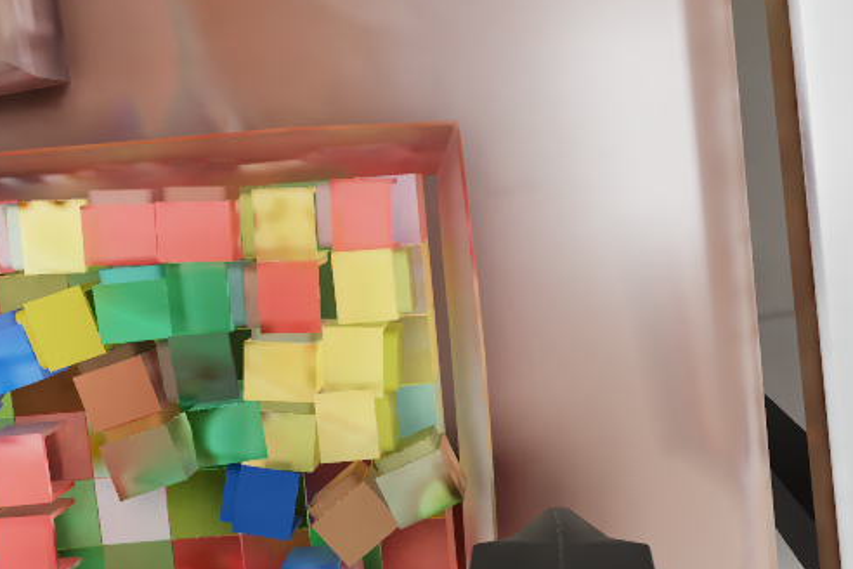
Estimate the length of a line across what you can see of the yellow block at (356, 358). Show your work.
Physical size ≈ 1.7 cm
Edge pixels: (322, 358), (403, 358)
Apparent size = 403 - 322 = 81 px
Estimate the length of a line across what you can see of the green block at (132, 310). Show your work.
Physical size ≈ 1.6 cm
Edge pixels: (130, 265), (135, 341)
Apparent size = √((135 - 130)² + (341 - 265)²) = 76 px
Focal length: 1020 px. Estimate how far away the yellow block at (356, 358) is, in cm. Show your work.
Distance = focal length · physical size / apparent size = 1020 · 1.7 / 81 = 21.4 cm
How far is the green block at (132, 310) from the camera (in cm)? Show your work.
Distance = focal length · physical size / apparent size = 1020 · 1.6 / 76 = 21.5 cm
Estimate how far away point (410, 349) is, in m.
0.23
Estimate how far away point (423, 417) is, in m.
0.23
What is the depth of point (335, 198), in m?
0.21
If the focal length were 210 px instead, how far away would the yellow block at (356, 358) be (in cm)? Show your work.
Distance = focal length · physical size / apparent size = 210 · 1.7 / 81 = 4.4 cm
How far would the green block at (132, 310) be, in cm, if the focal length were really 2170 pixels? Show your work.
Distance = focal length · physical size / apparent size = 2170 · 1.6 / 76 = 45.7 cm
